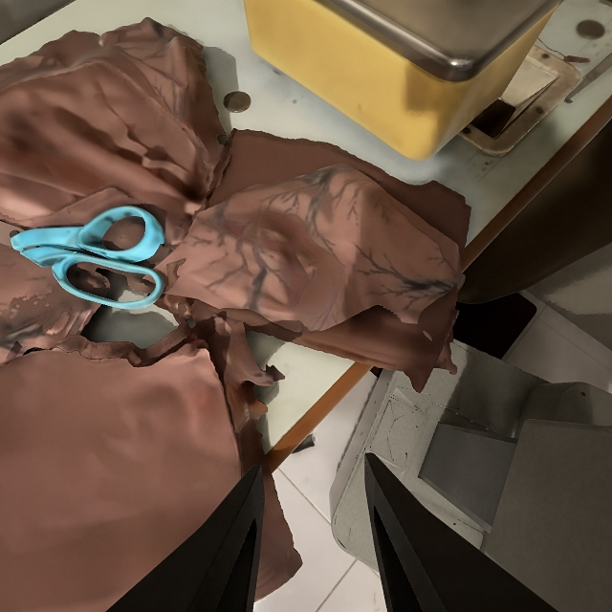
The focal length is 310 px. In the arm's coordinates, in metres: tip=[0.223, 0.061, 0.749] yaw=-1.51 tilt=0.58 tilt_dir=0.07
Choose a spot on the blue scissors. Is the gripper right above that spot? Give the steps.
Blue scissors: pixel (51, 240)
Going straight down, the gripper lands at: (319, 407)
Offset right in the picture: about -0.179 m
Offset up in the picture: about 0.139 m
Picture right, in the arm's axes = (cos(yaw), sin(yaw)) = (cos(-1.51), sin(-1.51)) = (0.061, -0.998)
Picture up, in the arm's axes = (-sin(yaw), cos(yaw)) = (0.998, 0.061)
Move = offset right * picture right + offset up * picture up = -0.179 * (0.061, -0.998) + 0.139 * (0.998, 0.061) = (0.128, 0.187) m
New position = tip + move = (0.223, 0.061) + (0.128, 0.187) = (0.351, 0.248) m
Distance to move = sqrt(0.128^2 + 0.187^2) = 0.227 m
Lined up (within 0.02 m)? 0.227 >= 0.02, so no
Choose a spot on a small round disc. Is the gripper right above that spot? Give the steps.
Small round disc: pixel (237, 100)
Going straight down, the gripper lands at: (319, 407)
Offset right in the picture: about -0.058 m
Offset up in the picture: about 0.293 m
Picture right, in the arm's axes = (cos(yaw), sin(yaw)) = (cos(-1.51), sin(-1.51)) = (0.061, -0.998)
Picture up, in the arm's axes = (-sin(yaw), cos(yaw)) = (0.998, 0.061)
Move = offset right * picture right + offset up * picture up = -0.058 * (0.061, -0.998) + 0.293 * (0.998, 0.061) = (0.289, 0.076) m
New position = tip + move = (0.223, 0.061) + (0.289, 0.076) = (0.512, 0.137) m
Distance to move = sqrt(0.289^2 + 0.076^2) = 0.299 m
Lined up (within 0.02 m)? 0.299 >= 0.02, so no
